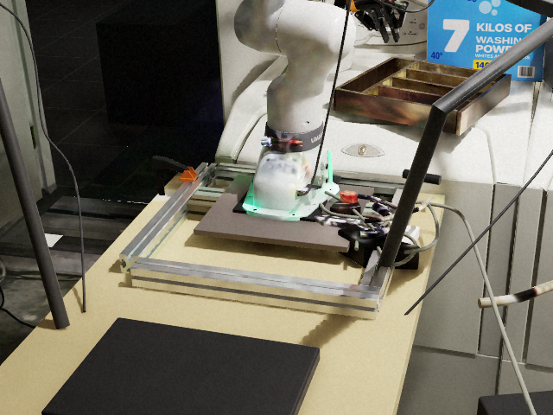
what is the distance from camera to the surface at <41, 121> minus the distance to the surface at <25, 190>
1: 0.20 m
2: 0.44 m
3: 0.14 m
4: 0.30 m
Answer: 4
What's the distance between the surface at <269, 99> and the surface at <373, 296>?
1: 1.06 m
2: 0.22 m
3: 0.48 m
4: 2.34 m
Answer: 3
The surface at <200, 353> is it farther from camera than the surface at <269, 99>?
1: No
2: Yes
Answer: 1
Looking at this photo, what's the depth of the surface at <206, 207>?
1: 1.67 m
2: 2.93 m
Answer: 1
